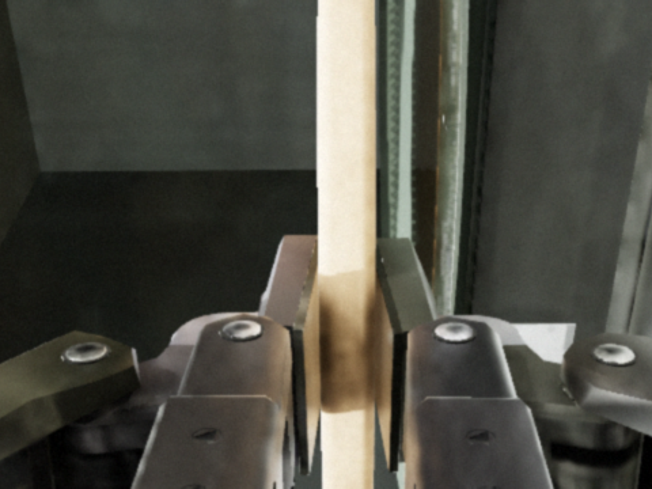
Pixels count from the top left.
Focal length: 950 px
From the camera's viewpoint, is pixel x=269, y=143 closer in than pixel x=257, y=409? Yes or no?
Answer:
No.
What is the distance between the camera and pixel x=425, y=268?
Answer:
271 mm.
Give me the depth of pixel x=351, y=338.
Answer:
143 mm.
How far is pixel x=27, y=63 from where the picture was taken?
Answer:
647 mm.
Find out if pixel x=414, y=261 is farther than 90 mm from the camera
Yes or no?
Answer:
Yes.
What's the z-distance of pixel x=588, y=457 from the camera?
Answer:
113 mm.
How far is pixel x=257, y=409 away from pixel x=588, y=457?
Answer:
43 mm.
